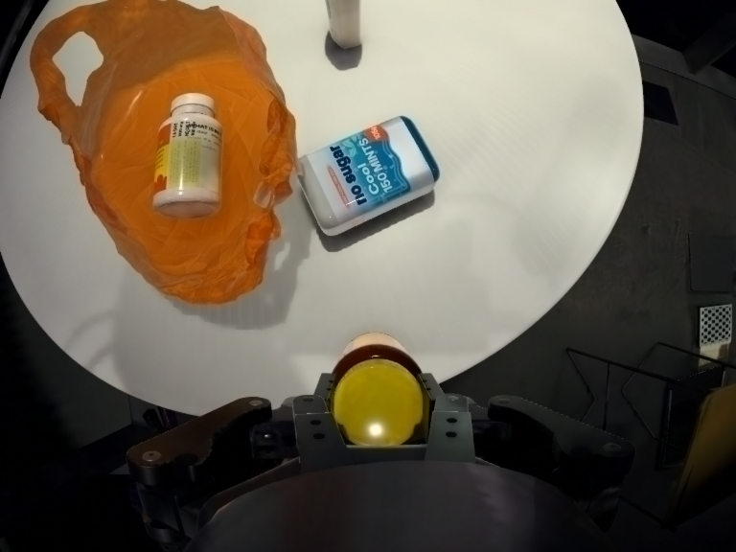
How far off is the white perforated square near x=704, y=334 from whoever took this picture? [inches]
48.6

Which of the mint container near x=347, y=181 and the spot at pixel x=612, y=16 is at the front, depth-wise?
mint container near x=347, y=181

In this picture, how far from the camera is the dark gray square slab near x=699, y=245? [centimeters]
127.6

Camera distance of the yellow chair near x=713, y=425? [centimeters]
56.9

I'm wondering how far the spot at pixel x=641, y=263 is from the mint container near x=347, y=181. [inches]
63.9

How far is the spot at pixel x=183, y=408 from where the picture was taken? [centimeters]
27.6

